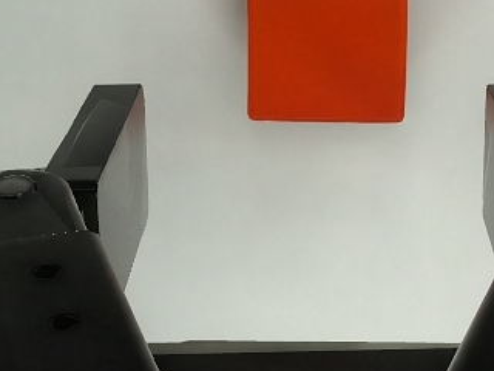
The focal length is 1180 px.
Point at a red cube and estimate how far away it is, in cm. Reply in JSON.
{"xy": [345, 14], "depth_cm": 21.6}
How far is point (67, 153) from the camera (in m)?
0.148
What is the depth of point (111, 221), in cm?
14.7
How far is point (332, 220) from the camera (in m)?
0.259
